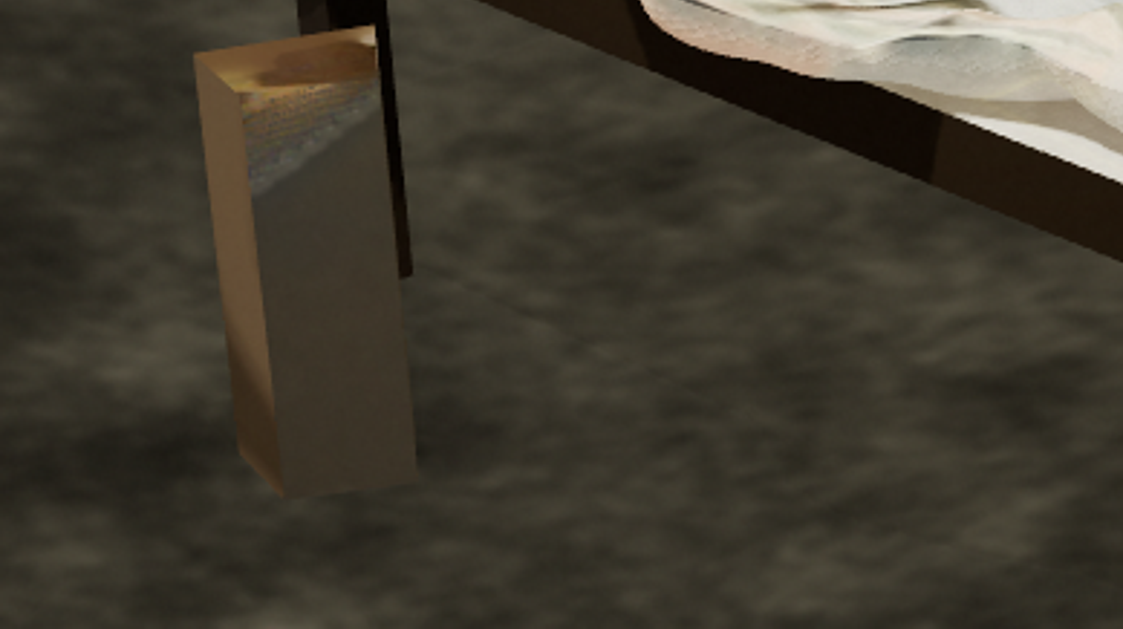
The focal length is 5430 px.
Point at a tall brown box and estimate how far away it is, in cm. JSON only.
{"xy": [316, 212], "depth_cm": 453.4}
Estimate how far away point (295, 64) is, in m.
4.527
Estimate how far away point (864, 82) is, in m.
4.309
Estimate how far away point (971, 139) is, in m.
4.238
